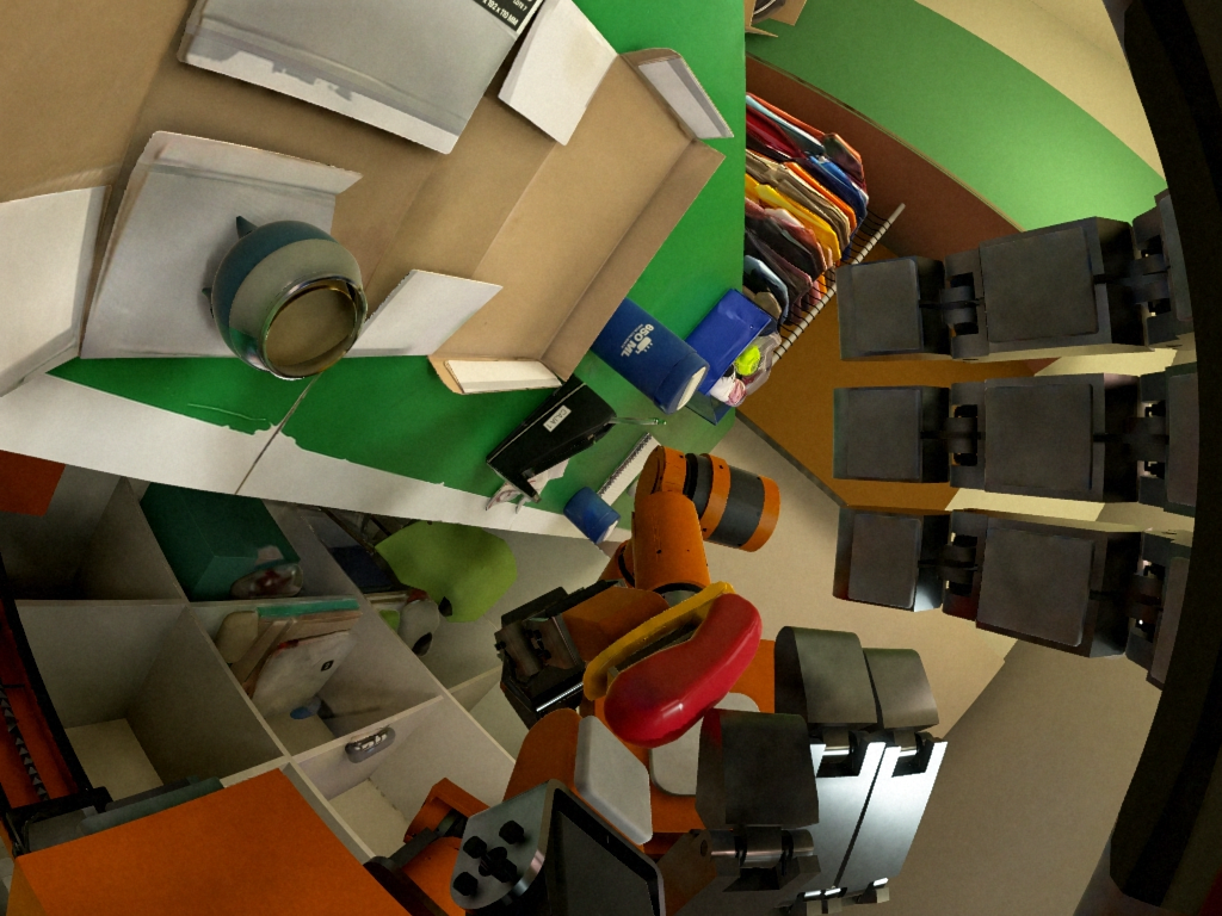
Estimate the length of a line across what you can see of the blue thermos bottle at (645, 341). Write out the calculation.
Real size: about 8.2 cm
Endpoints: (620, 374), (661, 323)
Apparent size = sqrt((661 - 620)^2 + (374 - 323)^2) = 65 px
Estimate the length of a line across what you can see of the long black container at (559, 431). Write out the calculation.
Real size: about 16.4 cm
Endpoints: (508, 483), (597, 394)
Apparent size = sqrt((597 - 508)^2 + (483 - 394)^2) = 126 px
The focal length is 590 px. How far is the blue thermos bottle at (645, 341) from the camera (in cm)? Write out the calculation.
Depth = focal length * real size / apparent size = 590 * 8.2 / 65 = 74.4 cm
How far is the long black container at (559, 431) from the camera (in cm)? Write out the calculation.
Depth = focal length * real size / apparent size = 590 * 16.4 / 126 = 76.8 cm
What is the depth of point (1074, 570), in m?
0.108
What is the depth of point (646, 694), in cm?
15.0
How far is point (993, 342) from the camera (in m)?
0.130
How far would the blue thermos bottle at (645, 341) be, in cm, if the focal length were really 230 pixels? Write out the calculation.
Depth = focal length * real size / apparent size = 230 * 8.2 / 65 = 29.0 cm
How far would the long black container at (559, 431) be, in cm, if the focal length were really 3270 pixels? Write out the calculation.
Depth = focal length * real size / apparent size = 3270 * 16.4 / 126 = 425.6 cm
